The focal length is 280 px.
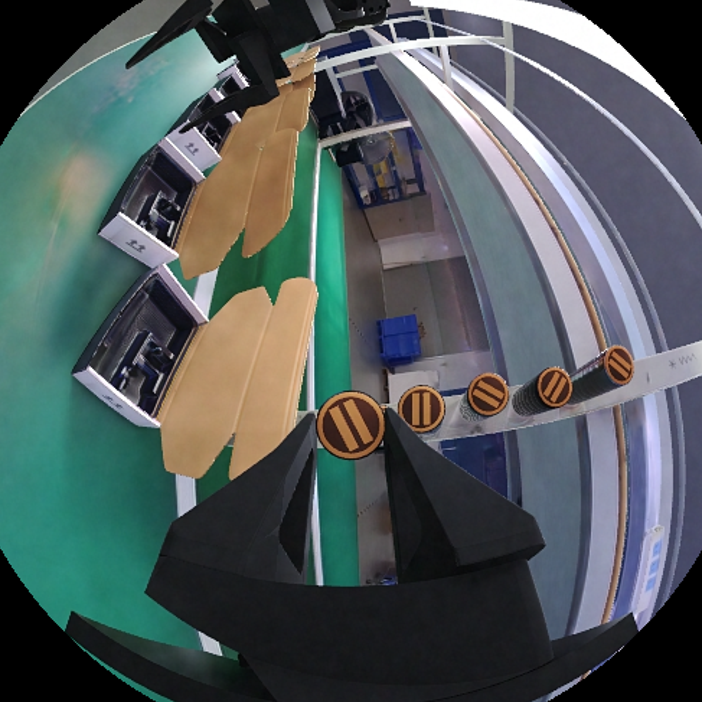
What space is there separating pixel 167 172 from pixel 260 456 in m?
0.454

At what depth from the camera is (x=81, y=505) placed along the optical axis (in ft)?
0.553

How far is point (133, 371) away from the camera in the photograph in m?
0.280

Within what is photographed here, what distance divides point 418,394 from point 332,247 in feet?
3.978

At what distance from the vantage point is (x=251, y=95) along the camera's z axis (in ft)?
0.489

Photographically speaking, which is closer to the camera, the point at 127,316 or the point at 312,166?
the point at 127,316

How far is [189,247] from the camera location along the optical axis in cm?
31.4

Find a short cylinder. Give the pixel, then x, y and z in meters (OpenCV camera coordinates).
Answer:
[355,425], at (0.002, 0.030, 0.110)

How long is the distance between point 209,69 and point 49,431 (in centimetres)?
84.4

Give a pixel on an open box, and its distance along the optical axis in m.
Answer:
(251, 173), 0.321 m

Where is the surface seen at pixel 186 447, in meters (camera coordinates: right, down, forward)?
(-0.167, 0.098, 0.238)

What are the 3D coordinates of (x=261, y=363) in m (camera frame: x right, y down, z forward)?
(-0.093, 0.014, 0.280)

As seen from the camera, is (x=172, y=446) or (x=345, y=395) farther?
(x=172, y=446)

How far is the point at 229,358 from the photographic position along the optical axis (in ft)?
0.992

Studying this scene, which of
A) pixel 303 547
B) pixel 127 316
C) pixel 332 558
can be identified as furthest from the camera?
pixel 332 558

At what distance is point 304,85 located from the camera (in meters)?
0.458

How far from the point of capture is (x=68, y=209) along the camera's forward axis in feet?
0.590

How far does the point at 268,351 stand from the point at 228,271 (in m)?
0.329

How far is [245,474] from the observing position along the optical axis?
0.063 metres
